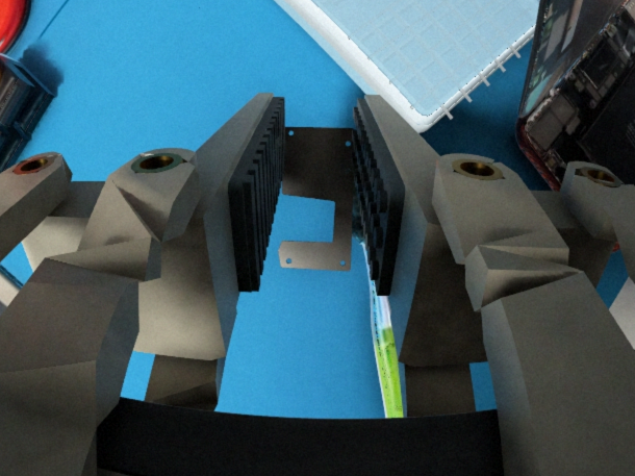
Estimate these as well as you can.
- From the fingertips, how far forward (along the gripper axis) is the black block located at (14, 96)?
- 42 mm
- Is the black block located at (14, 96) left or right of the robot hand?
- Left
